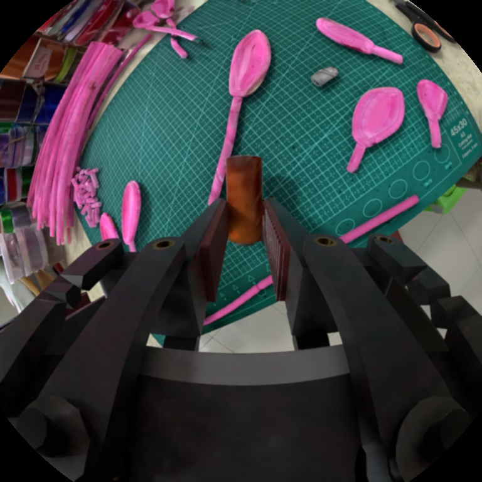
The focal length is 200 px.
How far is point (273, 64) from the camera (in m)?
0.117
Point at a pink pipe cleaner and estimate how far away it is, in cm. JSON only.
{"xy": [142, 42], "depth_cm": 13.7}
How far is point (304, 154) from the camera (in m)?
0.133
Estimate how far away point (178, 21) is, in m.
0.123
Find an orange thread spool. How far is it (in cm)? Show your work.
Position in the image: (241, 211)
Opposite edges: (244, 155), (245, 246)
Span in pixels = sqrt((245 - 244)^2 + (246 - 155)^2) = 91 px
Real span ≈ 5.5 cm
Depth = focal length * real span / span in pixels = 200 * 5.5 / 91 = 12.1 cm
